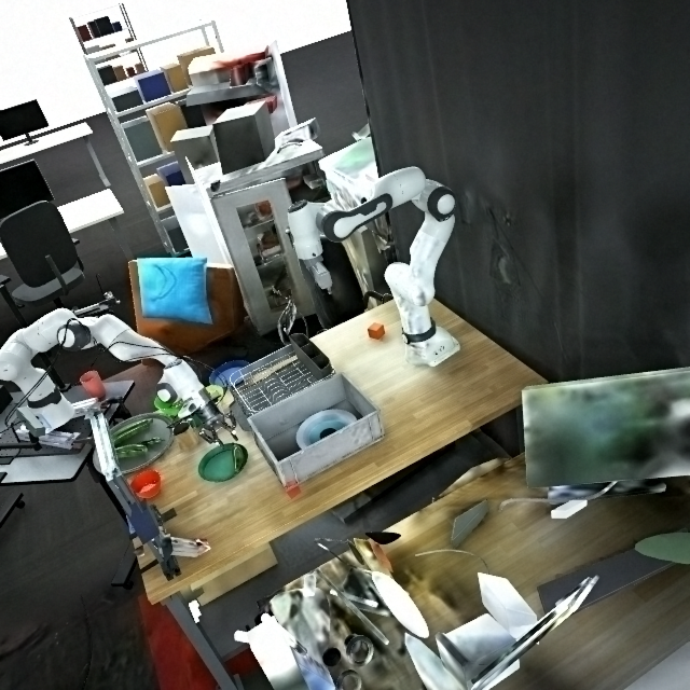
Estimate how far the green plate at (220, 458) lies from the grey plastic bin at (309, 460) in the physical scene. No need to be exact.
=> Best guess: 0.4 m.
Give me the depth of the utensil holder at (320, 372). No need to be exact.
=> Around 2.3 m.
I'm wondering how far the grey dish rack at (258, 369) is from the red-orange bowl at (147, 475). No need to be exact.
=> About 0.6 m, straight-line.
